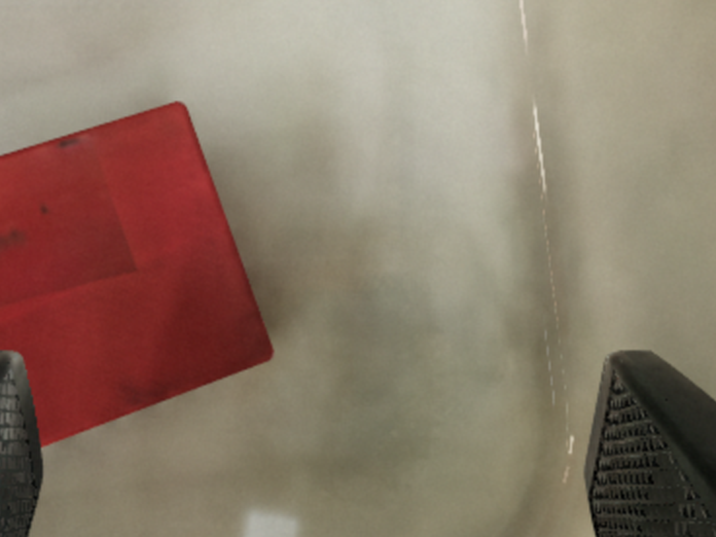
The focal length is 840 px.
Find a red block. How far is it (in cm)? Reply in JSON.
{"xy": [156, 322], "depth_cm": 14.5}
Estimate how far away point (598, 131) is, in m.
0.189
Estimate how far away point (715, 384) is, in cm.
15.8
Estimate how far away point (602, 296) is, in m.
0.193
